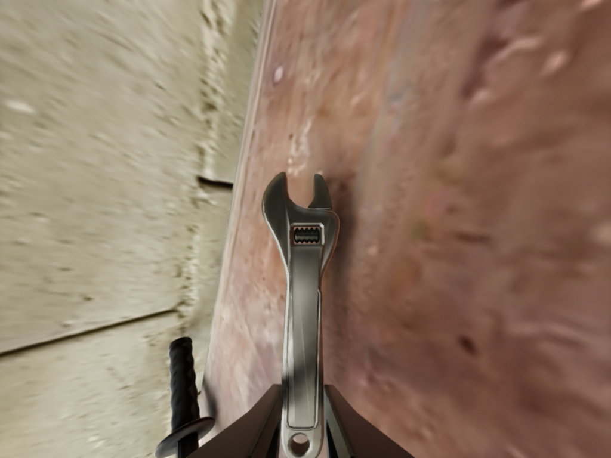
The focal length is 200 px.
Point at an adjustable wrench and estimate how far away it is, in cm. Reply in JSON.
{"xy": [302, 368], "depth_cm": 10.5}
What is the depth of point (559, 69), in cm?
6.7
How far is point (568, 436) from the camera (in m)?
0.065
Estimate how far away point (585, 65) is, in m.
0.064
